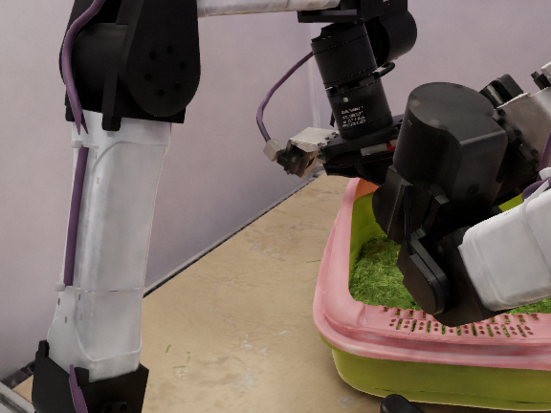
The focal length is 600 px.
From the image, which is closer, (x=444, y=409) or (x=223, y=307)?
(x=444, y=409)

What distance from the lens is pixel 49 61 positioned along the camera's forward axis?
0.72 m

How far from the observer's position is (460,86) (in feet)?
1.39

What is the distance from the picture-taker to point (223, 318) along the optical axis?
2.481ft

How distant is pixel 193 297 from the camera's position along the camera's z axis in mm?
806

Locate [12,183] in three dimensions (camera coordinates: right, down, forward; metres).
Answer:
(-0.315, -0.028, 0.706)

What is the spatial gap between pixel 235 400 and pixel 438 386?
0.673ft

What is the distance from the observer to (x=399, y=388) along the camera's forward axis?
1.884 feet

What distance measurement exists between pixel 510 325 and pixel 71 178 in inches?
21.39

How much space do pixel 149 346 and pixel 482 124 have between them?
489mm

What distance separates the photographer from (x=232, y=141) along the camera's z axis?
100.5 centimetres

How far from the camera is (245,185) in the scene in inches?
41.39

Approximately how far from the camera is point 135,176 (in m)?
0.43

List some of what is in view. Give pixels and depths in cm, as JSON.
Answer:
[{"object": "litter box", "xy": [530, 394], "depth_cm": 54.3}]

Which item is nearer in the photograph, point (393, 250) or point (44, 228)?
point (44, 228)

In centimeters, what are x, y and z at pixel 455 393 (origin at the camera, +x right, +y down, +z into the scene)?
(16.6, 17.3, 56.3)

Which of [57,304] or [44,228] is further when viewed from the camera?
[44,228]

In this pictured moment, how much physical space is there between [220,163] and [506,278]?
0.68m
